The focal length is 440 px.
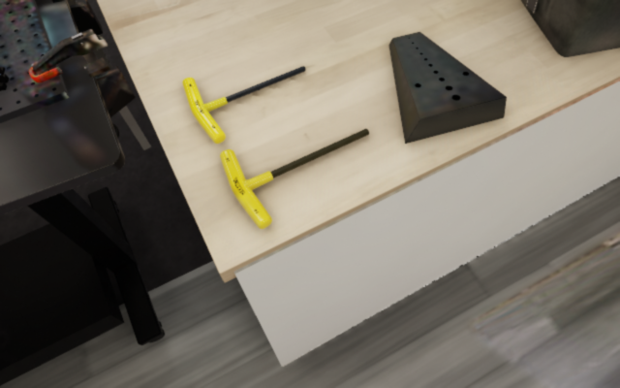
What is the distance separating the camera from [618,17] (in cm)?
64.5

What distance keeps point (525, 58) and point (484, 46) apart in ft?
0.22

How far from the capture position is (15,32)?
2.264 feet

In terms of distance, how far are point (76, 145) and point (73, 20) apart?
0.26 m

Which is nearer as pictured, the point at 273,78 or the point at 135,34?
the point at 273,78

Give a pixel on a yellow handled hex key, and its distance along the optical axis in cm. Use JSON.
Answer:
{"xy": [228, 156], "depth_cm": 59.9}

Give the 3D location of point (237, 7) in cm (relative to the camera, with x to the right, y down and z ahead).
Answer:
(-12.8, -33.0, 77.4)

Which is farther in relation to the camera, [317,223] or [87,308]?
[87,308]

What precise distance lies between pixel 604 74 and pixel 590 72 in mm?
20

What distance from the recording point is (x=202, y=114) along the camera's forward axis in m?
0.64

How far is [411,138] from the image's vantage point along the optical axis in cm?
61.9

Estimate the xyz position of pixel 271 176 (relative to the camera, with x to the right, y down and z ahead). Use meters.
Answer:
(-0.051, -0.024, 0.589)

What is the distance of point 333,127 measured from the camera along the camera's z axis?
0.64 metres

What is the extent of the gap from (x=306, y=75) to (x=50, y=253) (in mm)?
1021

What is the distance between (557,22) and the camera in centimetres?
68.6

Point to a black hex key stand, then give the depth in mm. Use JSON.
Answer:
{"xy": [420, 92], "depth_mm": 622}

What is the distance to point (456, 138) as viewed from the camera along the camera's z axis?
63.1cm

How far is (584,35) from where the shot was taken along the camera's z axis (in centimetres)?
66.4

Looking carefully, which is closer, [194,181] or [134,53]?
[194,181]
